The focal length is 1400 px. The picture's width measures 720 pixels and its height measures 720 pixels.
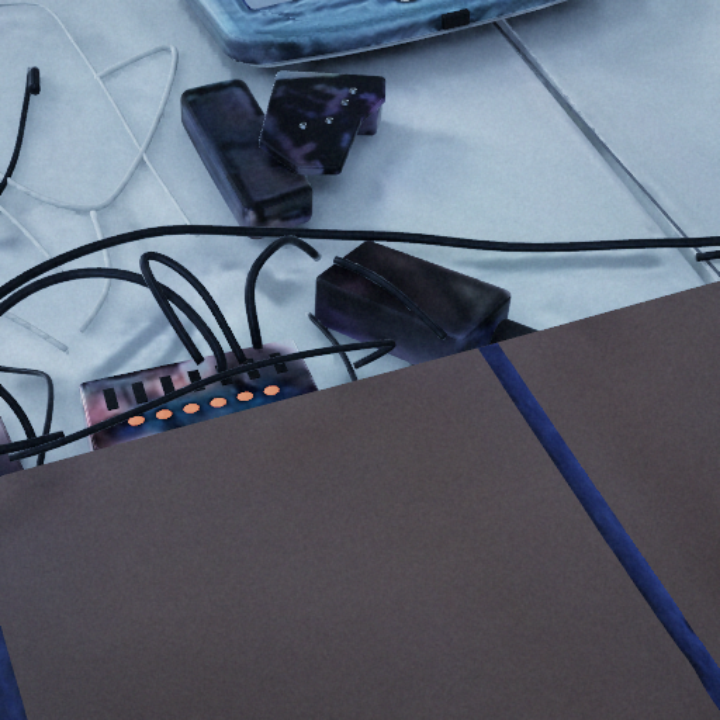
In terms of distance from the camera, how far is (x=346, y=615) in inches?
20.87

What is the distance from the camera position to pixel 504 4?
952mm

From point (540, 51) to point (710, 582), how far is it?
1.710ft

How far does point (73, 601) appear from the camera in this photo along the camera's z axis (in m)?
0.53

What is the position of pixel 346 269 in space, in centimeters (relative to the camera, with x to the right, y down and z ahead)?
(-0.7, -4.8, 75.0)

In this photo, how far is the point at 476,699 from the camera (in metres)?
0.51

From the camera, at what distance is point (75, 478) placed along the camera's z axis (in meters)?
0.57

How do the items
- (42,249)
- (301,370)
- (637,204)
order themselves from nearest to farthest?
(301,370) < (42,249) < (637,204)

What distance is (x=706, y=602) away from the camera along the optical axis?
1.774ft

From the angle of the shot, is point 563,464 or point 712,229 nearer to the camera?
point 563,464

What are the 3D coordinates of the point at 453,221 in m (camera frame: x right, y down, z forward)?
(0.056, -0.082, 0.834)

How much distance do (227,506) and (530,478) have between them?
0.413ft

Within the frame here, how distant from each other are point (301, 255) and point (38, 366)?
0.17 meters

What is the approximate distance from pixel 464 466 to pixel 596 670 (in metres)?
0.11

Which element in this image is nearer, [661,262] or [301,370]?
[301,370]

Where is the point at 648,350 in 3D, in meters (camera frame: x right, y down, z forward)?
(0.132, -0.004, 0.641)

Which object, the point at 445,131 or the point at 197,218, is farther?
the point at 445,131

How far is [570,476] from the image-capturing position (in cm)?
58.4

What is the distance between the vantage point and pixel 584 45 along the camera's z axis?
0.98m

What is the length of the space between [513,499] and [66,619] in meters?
0.18

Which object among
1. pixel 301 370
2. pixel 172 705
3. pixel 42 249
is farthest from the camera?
pixel 42 249

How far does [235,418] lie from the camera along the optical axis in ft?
1.97

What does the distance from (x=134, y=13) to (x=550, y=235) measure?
358 millimetres
